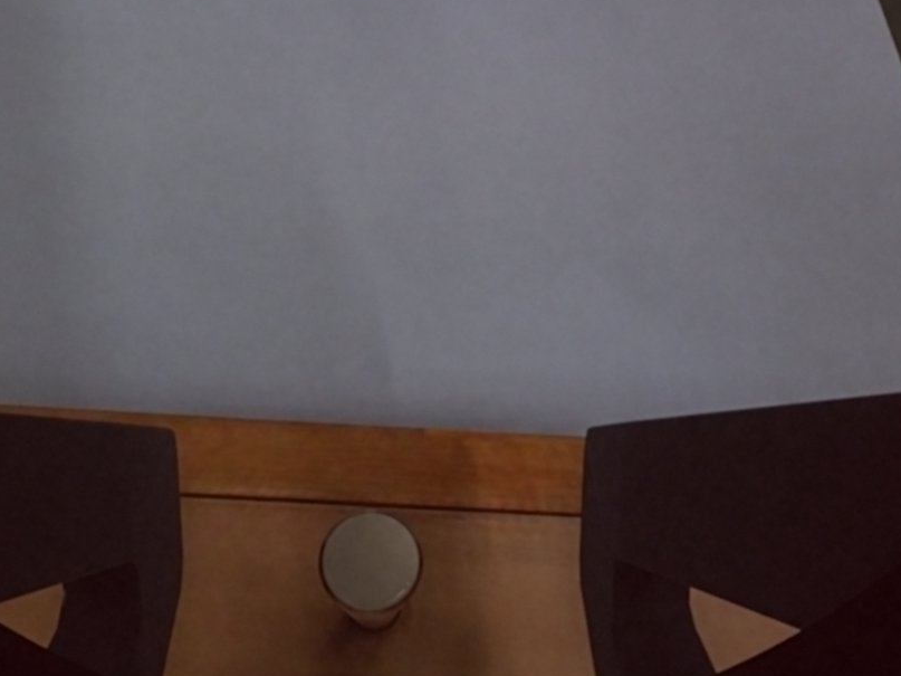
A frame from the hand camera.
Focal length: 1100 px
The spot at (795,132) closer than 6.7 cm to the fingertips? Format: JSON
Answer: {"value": false}
